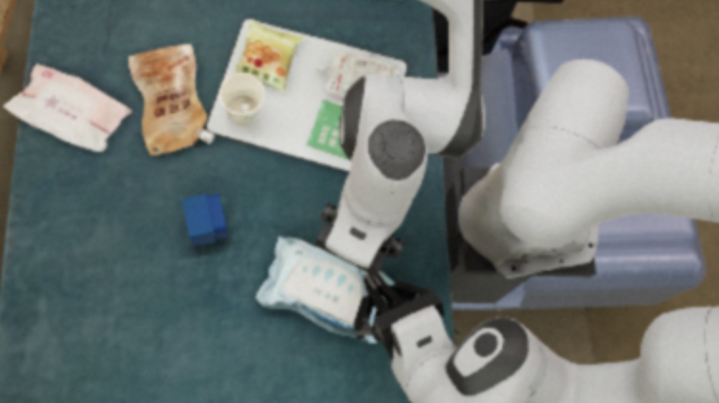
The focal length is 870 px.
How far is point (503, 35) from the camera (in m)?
1.94
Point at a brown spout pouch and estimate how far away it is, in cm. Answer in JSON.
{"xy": [165, 129], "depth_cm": 144.5}
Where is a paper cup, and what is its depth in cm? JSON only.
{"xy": [231, 100], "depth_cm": 147.5}
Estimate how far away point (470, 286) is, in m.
1.56
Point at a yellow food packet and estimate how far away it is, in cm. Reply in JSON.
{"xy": [267, 48], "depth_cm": 149.1}
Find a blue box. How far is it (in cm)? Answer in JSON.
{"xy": [202, 229], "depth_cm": 133.2}
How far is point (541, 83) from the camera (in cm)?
149.8
